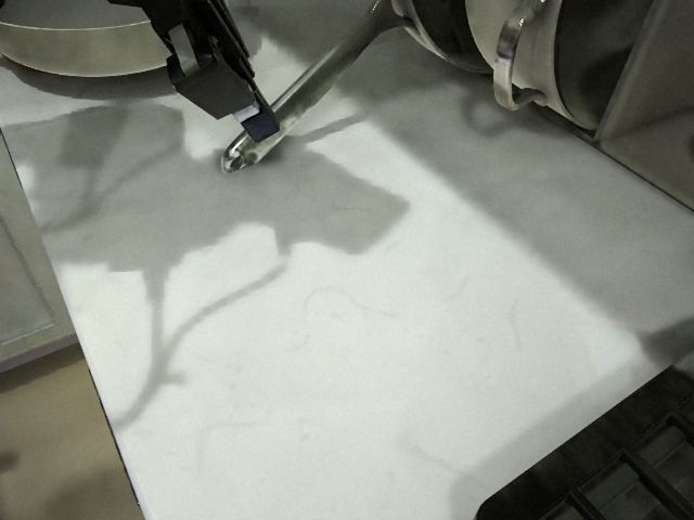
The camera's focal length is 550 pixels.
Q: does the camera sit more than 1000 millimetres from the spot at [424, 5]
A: no
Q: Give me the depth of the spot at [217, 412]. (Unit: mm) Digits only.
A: 293
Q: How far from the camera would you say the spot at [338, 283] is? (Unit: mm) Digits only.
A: 363
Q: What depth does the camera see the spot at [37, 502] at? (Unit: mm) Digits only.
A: 1157
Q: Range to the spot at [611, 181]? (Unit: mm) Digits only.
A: 457
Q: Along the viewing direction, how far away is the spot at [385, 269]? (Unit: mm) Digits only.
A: 374
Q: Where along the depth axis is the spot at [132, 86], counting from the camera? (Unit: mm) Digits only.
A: 534
